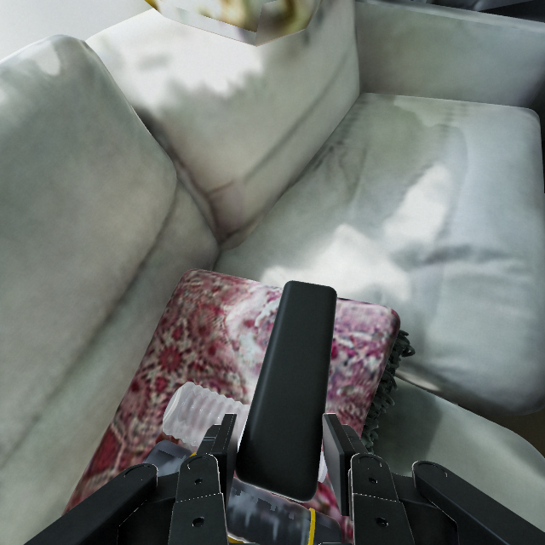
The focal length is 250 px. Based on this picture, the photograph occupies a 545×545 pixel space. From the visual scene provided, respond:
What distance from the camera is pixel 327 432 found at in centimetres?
11.4

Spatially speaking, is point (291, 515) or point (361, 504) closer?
point (361, 504)

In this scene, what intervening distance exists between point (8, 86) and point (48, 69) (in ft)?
0.148

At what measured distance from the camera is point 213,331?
357 millimetres

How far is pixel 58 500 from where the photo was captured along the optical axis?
14.04 inches

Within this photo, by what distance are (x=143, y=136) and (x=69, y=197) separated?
144mm

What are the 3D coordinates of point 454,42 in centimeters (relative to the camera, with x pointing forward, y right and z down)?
(75.9, 55.7, -70.5)

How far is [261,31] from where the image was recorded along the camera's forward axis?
0.907ft

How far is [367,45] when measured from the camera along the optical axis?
84.9cm

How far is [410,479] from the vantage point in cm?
8.3

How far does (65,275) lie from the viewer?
30.5 cm

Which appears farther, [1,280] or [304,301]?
[1,280]

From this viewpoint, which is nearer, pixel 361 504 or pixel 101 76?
pixel 361 504

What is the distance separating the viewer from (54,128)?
0.903 feet

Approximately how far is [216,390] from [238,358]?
5.6 centimetres

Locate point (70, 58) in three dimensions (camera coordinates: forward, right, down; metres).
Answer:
(0.281, -0.229, -0.243)

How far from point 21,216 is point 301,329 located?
0.319 m
